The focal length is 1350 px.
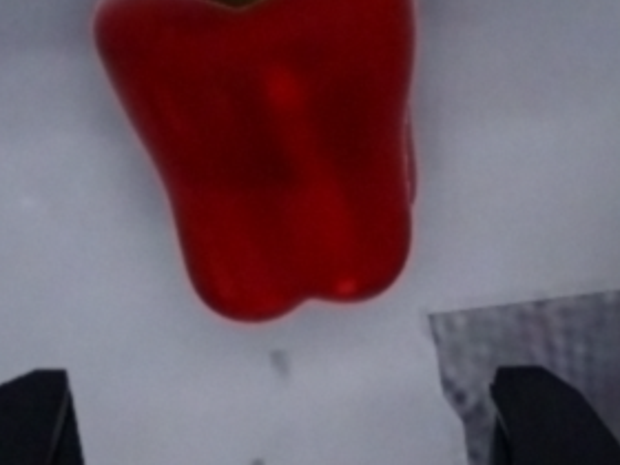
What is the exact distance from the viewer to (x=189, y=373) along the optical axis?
26.9 cm

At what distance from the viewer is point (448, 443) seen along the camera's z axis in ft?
0.904

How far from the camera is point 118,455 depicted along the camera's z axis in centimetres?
27.7

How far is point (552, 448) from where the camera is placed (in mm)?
156

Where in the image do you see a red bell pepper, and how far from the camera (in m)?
(304, 105), 0.199 m

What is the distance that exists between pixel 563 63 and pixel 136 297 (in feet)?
0.303

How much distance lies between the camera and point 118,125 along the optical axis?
246 mm

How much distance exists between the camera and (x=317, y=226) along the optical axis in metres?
0.215

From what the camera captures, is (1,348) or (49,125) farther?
(1,348)

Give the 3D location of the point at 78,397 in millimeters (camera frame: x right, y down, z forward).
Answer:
(-46, 33, 271)

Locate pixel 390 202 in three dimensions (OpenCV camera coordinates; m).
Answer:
(0.013, -0.005, 0.219)

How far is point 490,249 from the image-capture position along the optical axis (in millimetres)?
256

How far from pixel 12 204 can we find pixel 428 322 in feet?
0.271

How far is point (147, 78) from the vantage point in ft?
0.652

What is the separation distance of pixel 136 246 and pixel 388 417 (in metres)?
0.062

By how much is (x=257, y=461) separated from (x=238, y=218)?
8.1cm
